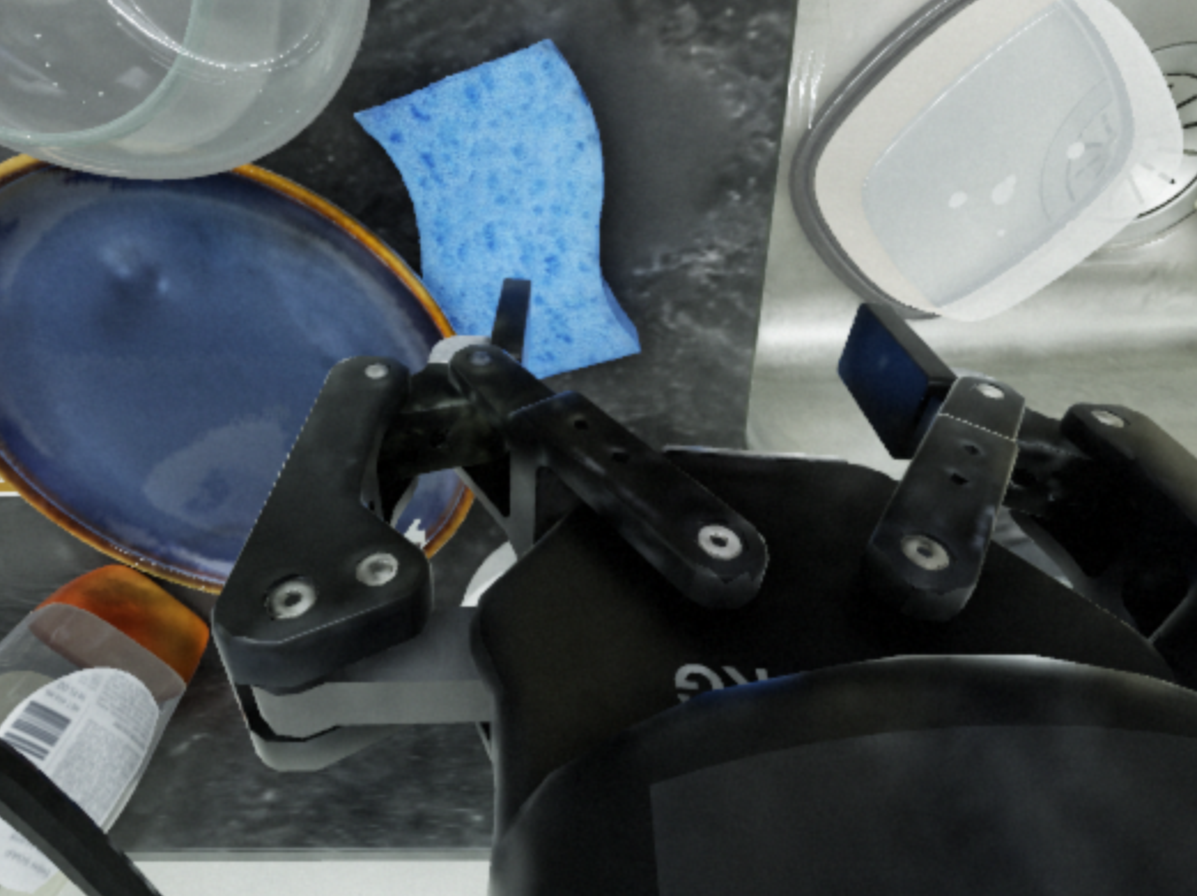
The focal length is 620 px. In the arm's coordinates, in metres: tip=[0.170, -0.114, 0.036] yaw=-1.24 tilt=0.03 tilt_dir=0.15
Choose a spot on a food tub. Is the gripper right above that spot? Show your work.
Food tub: pixel (986, 164)
Going straight down, the gripper lands at: (650, 218)
Gap right in the image ≈ 0.178 m
Gap up in the image ≈ 0.013 m
Image right, in the arm's axes = (cos(yaw), sin(yaw)) = (cos(-1.24), sin(-1.24)) = (0.325, -0.946)
Image up, in the arm's axes = (-sin(yaw), cos(yaw)) = (0.946, 0.325)
Move = gap right × image right + gap up × image up = 0.178 × (0.325, -0.946) + 0.013 × (0.946, 0.325) = (0.070, -0.164) m
Target = tip + move = (0.170, -0.114) + (0.070, -0.164) = (0.240, -0.278) m
Length of the move = √(0.070² + (-0.164)²) = 0.178 m
Lined up (within 0.02 m)? 0.178 ≥ 0.02, so no
